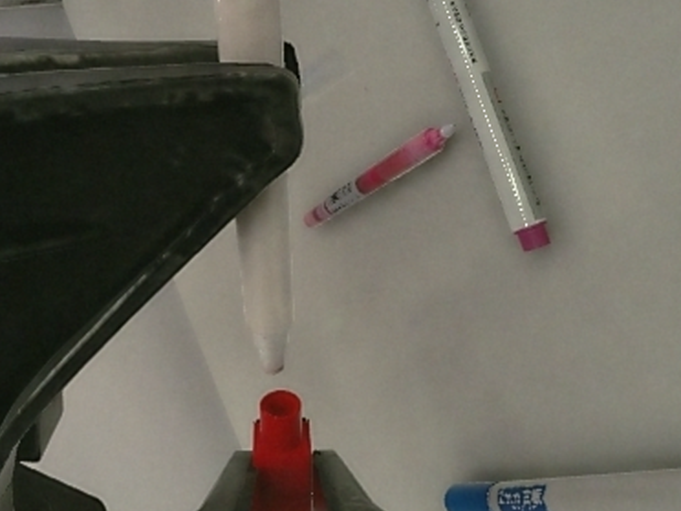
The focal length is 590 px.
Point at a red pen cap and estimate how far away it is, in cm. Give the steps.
Location: (271, 460)
Edges: (252, 458), (311, 456)
Size in pixels = √((311 - 252)² + (458 - 456)²) = 59 px
Actual size ≈ 1.3 cm
Distance from the camera = focal length · actual size / size in pixels = 590 · 1.3 / 59 = 13.0 cm
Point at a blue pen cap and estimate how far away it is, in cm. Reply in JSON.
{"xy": [458, 500], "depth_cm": 25.6}
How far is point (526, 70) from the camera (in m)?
0.18
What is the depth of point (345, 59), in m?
0.26
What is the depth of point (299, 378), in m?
0.41
